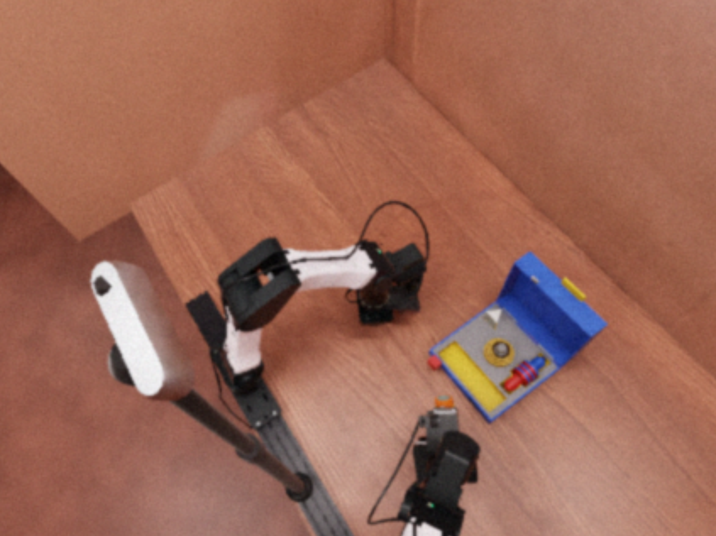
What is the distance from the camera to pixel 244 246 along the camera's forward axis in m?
1.365

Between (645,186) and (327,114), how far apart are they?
800 mm

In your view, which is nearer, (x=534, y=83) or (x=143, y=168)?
(x=534, y=83)

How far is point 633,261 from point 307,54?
34.53 inches

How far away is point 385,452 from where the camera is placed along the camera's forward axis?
1.148 m

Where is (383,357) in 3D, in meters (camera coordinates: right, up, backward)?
(0.050, -0.191, -1.232)

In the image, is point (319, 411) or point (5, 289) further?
point (5, 289)

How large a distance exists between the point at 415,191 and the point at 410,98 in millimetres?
295

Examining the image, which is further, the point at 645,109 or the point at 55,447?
the point at 55,447

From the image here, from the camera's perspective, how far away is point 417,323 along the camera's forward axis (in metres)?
1.262

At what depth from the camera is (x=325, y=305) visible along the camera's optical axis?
1289 mm

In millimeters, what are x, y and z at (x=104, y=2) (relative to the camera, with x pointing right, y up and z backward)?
(-471, 494, -999)

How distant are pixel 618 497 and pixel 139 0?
1.285 meters

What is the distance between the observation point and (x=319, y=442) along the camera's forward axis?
116.0 centimetres

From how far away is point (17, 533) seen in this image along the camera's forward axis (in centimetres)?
177.8

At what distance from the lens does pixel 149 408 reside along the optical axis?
76.52 inches

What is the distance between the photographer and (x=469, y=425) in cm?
116.6
